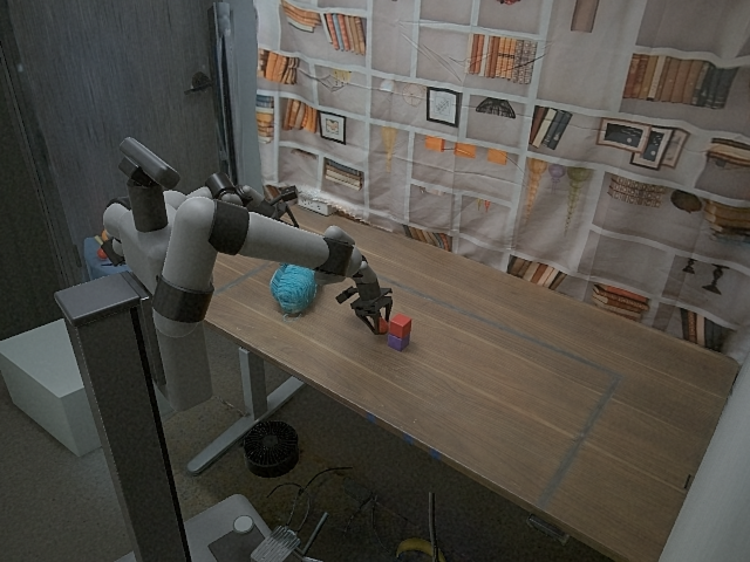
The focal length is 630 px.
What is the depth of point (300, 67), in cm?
203.7
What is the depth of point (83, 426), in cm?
234.1
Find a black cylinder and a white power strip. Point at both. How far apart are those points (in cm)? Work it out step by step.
Black cylinder: pixel (279, 444), depth ≈ 235.8 cm
White power strip: pixel (324, 211), depth ≈ 220.9 cm
Offset across the image ≈ 87.3 cm
Depth offset = 235.8 − 220.9 = 14.9 cm
Total distance = √(offset across the image² + depth offset²) = √(87.3² + 14.9²) = 88.6 cm
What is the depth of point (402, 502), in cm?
226.4
